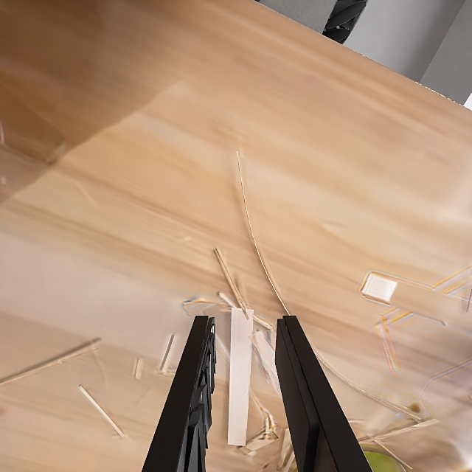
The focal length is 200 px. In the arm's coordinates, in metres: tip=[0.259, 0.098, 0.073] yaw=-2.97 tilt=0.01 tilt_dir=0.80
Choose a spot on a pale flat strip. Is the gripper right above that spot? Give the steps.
Pale flat strip: at (238, 404)
Going straight down, the gripper lands at: (244, 321)
Gap right in the image ≈ -0.003 m
Gap up in the image ≈ -0.065 m
Image right, in the arm's axes = (cos(yaw), sin(yaw)) = (cos(-2.97), sin(-2.97)) = (-0.985, -0.171)
Image up, in the arm's axes = (-sin(yaw), cos(yaw)) = (0.171, -0.985)
Move = gap right × image right + gap up × image up = -0.003 × (-0.985, -0.171) + (-0.065) × (0.171, -0.985) = (-0.008, 0.065) m
New position = tip + move = (0.259, 0.098) + (-0.008, 0.065) = (0.251, 0.163) m
Length of the move = √((-0.008)² + 0.065²) = 0.065 m
Lined up (within 0.02 m)? 0.065 ≥ 0.02, so no
